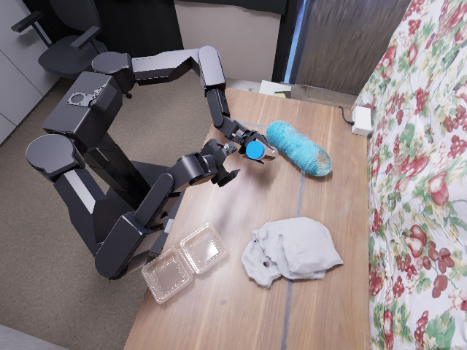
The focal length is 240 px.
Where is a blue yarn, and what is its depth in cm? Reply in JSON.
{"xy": [298, 148], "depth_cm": 97.6}
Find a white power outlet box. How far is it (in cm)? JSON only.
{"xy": [357, 120], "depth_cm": 111.1}
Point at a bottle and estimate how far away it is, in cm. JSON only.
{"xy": [269, 153], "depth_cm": 88.1}
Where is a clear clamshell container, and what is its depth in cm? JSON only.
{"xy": [208, 240], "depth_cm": 89.1}
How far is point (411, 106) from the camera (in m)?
0.822
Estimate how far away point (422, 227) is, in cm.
63.7
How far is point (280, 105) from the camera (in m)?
1.221
